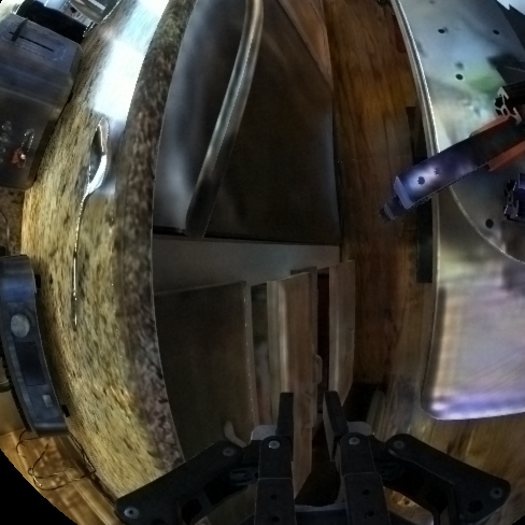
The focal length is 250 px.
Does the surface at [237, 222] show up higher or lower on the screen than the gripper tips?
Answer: higher
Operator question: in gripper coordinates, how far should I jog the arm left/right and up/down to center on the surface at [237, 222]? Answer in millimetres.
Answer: left by 81 millimetres and up by 106 millimetres
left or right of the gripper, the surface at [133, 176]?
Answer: left
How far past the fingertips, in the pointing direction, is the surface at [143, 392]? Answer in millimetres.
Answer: 6 millimetres
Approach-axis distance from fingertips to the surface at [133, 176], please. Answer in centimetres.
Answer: 2.1 centimetres
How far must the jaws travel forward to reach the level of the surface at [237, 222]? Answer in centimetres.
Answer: 20.0 centimetres
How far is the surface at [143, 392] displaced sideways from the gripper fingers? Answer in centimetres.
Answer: left by 11.0 centimetres
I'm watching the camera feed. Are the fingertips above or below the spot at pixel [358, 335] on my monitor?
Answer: below
